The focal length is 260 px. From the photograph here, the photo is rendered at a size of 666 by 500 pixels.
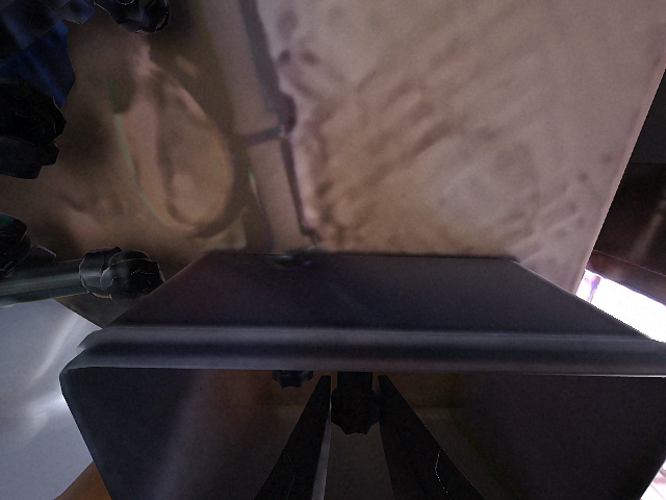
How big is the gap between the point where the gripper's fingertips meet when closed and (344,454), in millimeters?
39

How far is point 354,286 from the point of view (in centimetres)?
8.4

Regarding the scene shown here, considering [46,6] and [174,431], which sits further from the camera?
[174,431]

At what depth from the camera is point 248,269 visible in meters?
0.10

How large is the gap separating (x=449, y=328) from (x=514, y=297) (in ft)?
0.10

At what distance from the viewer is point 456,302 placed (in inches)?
3.01

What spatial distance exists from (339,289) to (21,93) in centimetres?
11.0

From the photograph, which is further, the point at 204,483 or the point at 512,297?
the point at 204,483

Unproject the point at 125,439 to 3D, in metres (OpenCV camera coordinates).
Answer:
(-0.057, 0.052, 0.071)

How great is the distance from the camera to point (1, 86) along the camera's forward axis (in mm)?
73

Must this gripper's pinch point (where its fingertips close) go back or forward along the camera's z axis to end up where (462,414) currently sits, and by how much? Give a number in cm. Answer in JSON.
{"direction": "forward", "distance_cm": 3.0}

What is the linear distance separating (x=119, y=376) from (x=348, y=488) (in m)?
0.10

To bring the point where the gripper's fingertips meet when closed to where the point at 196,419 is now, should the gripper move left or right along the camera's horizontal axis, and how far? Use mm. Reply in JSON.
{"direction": "left", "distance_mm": 64}

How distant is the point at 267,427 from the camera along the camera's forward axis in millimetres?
130

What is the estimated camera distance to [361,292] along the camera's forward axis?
0.08m

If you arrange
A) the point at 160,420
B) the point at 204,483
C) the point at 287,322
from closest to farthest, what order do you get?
the point at 287,322, the point at 160,420, the point at 204,483

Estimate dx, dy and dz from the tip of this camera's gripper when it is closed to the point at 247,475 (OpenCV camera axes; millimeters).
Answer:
(-44, 40, 1)

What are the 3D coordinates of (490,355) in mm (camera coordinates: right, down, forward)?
(35, 24, 58)

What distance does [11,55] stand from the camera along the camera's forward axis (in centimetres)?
8.1

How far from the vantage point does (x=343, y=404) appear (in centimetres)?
9.7

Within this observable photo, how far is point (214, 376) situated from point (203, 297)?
0.07 meters

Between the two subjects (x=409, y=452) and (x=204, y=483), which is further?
(x=204, y=483)

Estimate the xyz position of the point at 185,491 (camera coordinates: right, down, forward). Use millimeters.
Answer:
(-57, 94, 101)

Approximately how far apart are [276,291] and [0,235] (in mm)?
98

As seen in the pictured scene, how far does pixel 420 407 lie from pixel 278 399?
0.253ft

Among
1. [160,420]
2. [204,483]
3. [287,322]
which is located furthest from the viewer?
[204,483]

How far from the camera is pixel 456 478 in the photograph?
0.07 m
